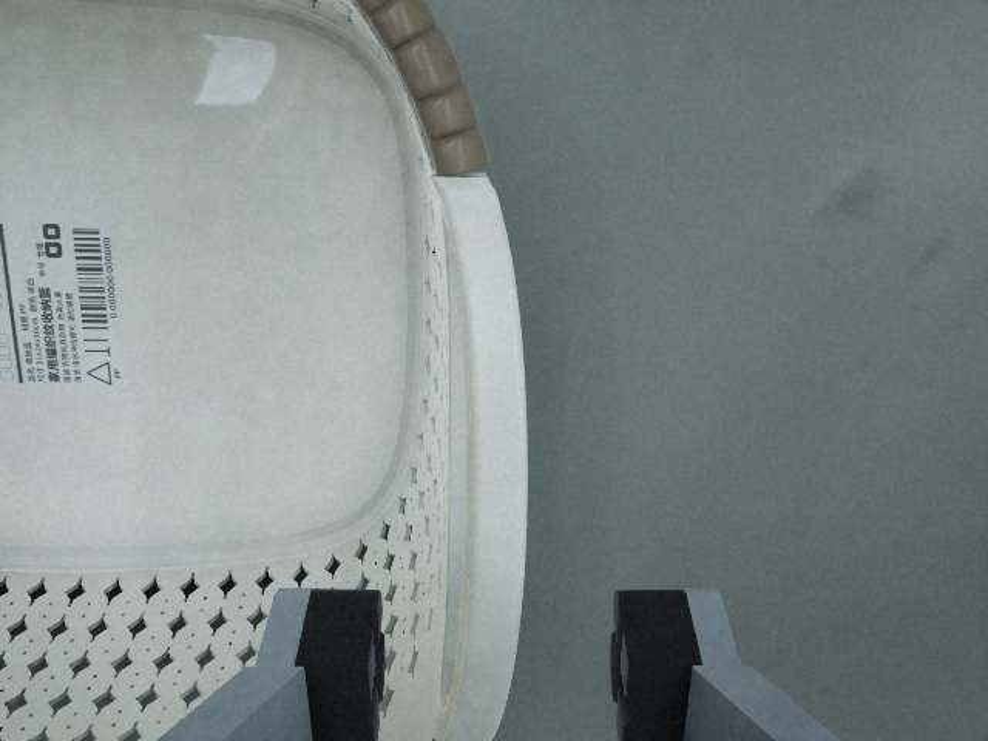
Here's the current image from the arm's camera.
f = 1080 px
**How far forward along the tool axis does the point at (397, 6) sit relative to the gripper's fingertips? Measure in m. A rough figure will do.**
0.05 metres.

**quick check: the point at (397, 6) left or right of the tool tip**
Left.

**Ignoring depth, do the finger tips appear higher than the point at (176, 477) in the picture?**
No.

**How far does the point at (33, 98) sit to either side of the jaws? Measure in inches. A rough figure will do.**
5 inches to the left.

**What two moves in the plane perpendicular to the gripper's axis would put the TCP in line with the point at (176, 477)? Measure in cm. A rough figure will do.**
10 centimetres to the left, then 9 centimetres down.

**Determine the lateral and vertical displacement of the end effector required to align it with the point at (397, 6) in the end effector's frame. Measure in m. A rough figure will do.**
0.02 metres to the left, then 0.08 metres up.

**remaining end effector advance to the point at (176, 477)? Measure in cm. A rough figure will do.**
17 centimetres.

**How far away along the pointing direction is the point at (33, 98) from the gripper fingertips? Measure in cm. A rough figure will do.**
19 centimetres.

